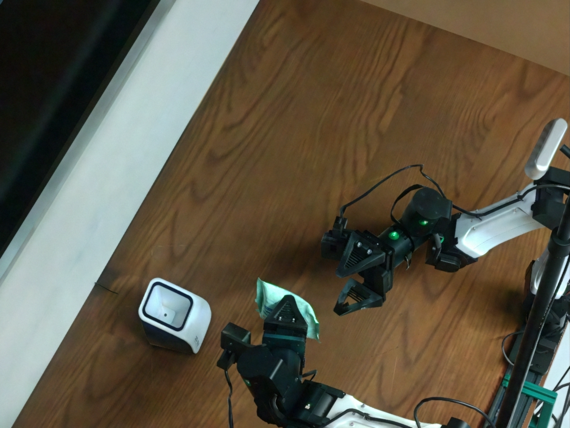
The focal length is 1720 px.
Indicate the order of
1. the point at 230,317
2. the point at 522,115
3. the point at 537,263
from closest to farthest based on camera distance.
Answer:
the point at 537,263
the point at 230,317
the point at 522,115

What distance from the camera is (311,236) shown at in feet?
10.31

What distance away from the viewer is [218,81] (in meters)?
3.33

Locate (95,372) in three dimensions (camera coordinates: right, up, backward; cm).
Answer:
(-33.2, -27.7, -300.0)

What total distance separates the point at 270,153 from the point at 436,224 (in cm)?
56.0

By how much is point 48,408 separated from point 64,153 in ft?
1.50

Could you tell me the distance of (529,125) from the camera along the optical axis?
3272mm

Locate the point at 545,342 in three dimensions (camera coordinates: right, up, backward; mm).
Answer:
(452, -222, -2973)

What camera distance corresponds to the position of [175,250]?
123.25 inches

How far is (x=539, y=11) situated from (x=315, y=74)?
45.1cm

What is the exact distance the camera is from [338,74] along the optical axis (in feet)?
10.96

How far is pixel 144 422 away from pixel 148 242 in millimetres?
360

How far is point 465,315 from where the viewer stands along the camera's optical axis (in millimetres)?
3056

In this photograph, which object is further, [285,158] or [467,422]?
[285,158]

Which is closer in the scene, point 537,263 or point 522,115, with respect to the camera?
point 537,263

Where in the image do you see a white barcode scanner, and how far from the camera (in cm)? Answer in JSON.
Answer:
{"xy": [176, 317], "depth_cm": 301.0}

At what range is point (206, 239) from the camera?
314.3cm

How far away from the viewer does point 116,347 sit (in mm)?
3026
